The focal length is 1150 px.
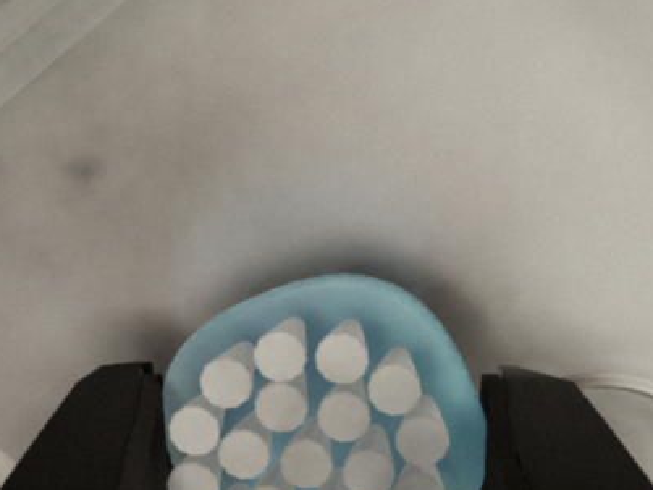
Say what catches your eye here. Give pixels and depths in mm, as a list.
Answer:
- light blue brush (317, 432): 133 mm

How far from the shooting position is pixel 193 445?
13.0 cm

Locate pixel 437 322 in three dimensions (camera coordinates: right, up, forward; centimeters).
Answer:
(1.3, -0.9, 13.8)

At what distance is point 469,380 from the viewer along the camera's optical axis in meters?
0.139

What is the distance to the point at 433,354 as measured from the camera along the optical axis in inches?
5.44

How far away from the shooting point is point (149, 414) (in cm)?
13.4

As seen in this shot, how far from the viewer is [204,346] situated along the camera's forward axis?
14.1cm

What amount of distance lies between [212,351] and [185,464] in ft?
0.052

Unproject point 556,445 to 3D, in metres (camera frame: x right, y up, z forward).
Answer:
(0.026, -0.022, 0.130)

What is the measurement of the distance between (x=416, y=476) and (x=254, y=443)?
18 mm

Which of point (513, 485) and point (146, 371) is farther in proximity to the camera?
point (146, 371)

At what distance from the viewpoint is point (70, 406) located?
13.5 centimetres

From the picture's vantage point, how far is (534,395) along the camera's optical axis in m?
0.139

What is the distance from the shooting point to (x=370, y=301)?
0.138 meters

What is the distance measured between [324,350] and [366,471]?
14 mm
